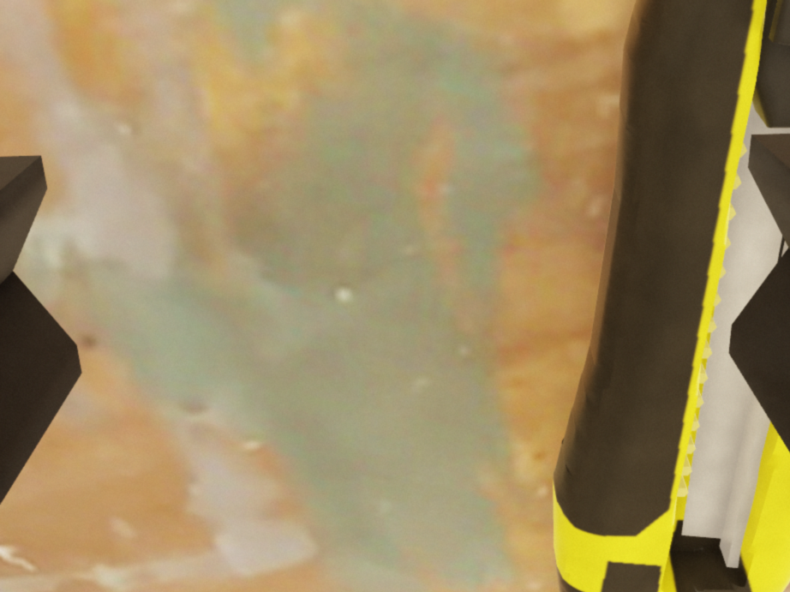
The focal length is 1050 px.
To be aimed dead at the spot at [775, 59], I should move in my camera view up.
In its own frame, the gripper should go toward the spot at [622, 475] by 3.3 cm to the right and 5.5 cm down.
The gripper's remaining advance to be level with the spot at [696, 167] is 3.4 cm.
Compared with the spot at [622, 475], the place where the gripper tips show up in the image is higher.
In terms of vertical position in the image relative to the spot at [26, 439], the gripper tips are further up.
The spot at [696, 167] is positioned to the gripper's right.
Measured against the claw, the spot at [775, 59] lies right.
